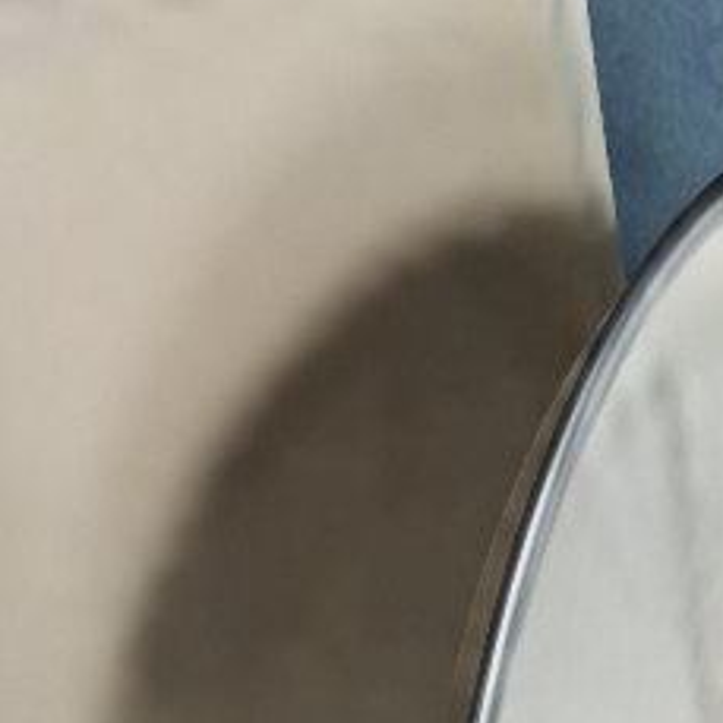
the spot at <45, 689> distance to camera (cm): 17.4
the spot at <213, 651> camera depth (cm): 18.9
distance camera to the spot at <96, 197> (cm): 17.4
